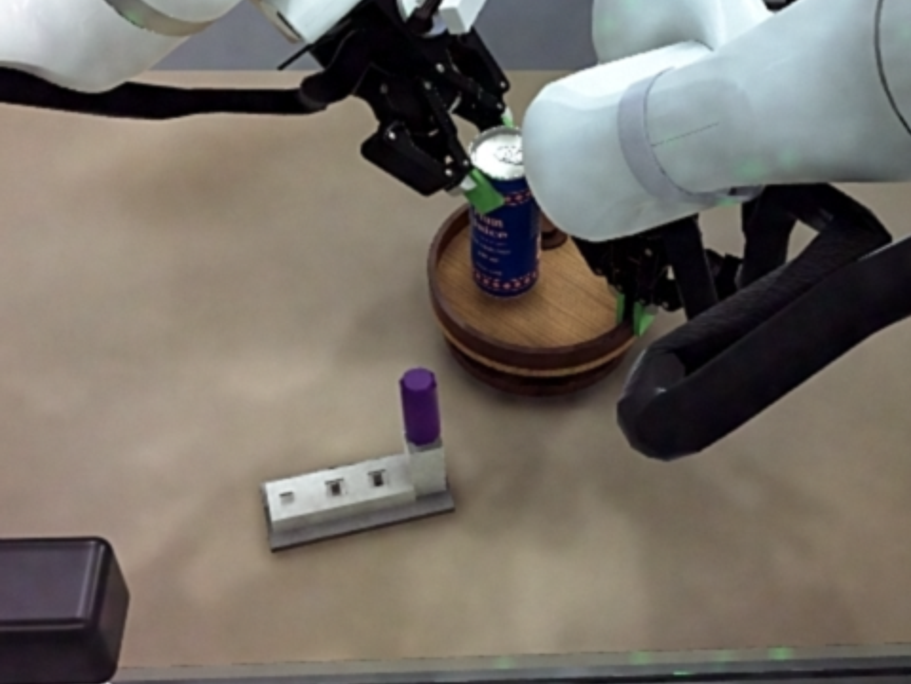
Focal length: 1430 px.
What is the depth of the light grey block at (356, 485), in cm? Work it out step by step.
Real size ≈ 12.7 cm
Edge pixels: (264, 507), (443, 466)
Size in the image = √((443 − 264)² + (507 − 466)²) = 184 px
Distance from the camera = focal length × real size / size in the image = 1430 × 12.7 / 184 = 98.7 cm
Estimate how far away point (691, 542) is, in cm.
102.0
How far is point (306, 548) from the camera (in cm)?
100.1
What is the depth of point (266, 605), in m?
0.970
